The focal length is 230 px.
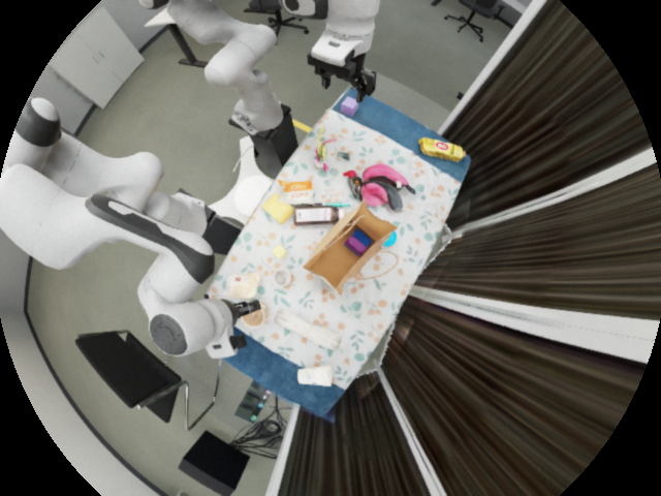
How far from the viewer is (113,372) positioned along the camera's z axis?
59.1 centimetres

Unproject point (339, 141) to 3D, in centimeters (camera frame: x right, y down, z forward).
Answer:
(3.3, -39.8, 80.4)

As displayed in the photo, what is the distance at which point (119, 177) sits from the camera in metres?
0.340

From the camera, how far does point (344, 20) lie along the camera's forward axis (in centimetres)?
24.8

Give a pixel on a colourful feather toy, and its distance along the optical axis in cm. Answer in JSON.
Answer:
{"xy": [323, 153], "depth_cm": 74.2}

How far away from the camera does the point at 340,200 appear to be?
30.63 inches

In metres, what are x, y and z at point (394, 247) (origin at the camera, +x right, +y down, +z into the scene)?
(0.213, -0.002, 0.762)

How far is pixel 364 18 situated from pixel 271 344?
88.4cm

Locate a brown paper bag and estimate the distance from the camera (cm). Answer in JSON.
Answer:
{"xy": [343, 262], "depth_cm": 75.4}

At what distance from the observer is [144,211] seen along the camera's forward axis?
481 millimetres

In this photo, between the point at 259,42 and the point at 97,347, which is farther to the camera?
the point at 97,347

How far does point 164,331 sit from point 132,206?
33.9 centimetres

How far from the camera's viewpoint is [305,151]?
0.796 m

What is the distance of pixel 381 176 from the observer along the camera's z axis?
72.3 centimetres

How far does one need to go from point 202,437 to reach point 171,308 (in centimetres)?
184.2

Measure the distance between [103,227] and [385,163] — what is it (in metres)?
0.824

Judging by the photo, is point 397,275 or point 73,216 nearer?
point 73,216

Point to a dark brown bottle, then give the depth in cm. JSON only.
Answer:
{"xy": [300, 217], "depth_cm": 73.1}

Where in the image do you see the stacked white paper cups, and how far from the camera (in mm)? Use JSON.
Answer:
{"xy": [306, 376], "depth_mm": 661}

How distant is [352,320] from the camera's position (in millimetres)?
736

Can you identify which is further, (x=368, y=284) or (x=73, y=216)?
(x=368, y=284)
